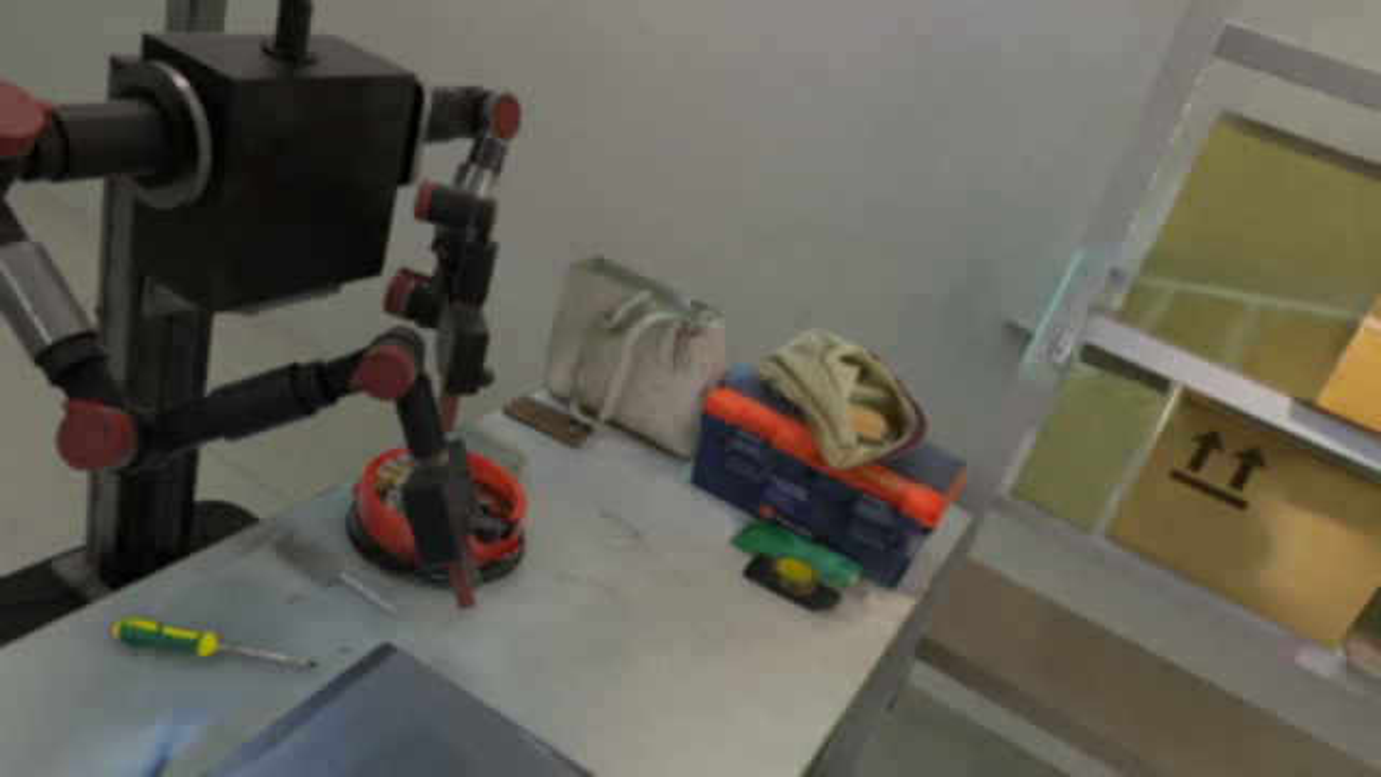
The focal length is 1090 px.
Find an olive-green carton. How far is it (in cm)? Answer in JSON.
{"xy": [1097, 409], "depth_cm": 186.1}
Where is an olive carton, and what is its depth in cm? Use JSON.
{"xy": [1310, 234], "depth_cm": 164.8}
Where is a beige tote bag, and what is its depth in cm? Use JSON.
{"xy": [629, 385], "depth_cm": 182.6}
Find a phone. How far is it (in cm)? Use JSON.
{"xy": [570, 434], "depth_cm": 180.0}
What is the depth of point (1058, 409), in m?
1.891
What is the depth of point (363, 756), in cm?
93.5
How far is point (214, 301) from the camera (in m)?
1.346
